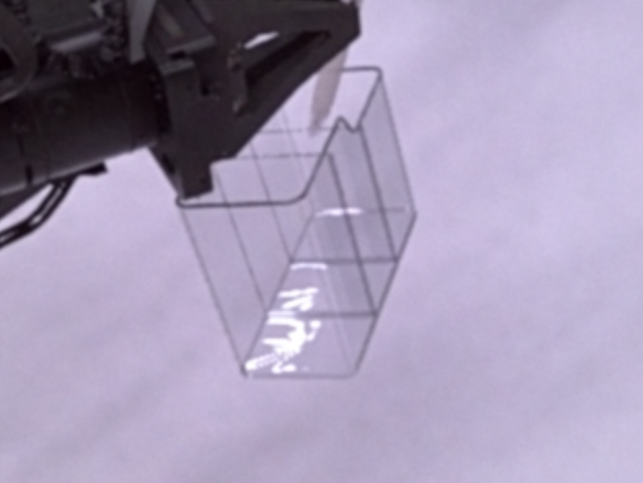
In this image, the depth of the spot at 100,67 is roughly 69.7 cm.
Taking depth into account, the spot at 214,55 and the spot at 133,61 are 3.3 cm apart.
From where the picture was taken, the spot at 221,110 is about 73.5 cm away.
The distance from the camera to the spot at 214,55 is 69.9 cm.
